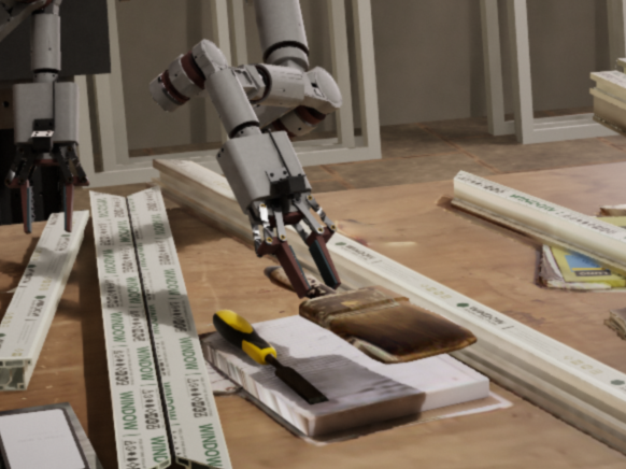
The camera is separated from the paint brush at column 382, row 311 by 2.0 meters.
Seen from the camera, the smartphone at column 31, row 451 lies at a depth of 1.9 meters.
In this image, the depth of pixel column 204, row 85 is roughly 2.2 meters.
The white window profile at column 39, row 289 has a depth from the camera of 2.3 meters.
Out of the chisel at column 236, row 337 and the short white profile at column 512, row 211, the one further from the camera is the short white profile.
